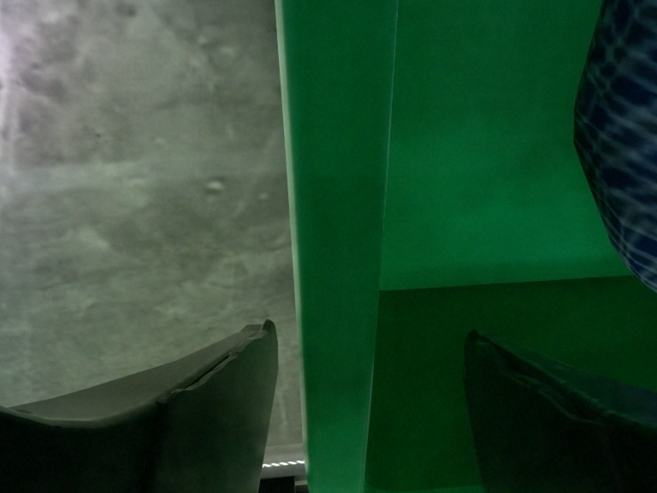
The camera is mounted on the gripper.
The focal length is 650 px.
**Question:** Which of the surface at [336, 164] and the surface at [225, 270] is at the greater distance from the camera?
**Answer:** The surface at [225, 270].

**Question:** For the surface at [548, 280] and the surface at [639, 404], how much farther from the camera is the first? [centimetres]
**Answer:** 10.6 centimeters.

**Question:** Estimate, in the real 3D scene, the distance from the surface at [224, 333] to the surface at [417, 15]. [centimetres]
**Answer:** 10.6 centimeters.

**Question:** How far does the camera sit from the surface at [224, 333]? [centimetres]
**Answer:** 18.7 centimeters.

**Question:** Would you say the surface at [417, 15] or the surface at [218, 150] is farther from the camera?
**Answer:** The surface at [218, 150].

